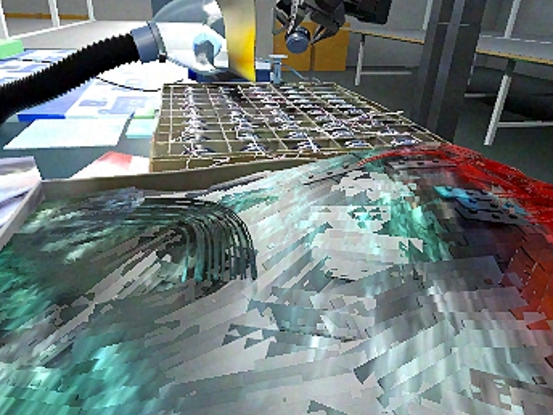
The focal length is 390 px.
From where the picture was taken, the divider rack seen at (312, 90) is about 84 centimetres away.
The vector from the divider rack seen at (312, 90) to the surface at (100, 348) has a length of 74 centimetres.
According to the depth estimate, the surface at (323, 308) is 20 centimetres from the camera.
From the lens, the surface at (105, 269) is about 25 centimetres away.
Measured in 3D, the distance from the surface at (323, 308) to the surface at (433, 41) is 119 centimetres.
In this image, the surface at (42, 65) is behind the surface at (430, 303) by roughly 109 centimetres.
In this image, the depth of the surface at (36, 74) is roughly 63 centimetres.
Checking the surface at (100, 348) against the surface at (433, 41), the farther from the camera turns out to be the surface at (433, 41).
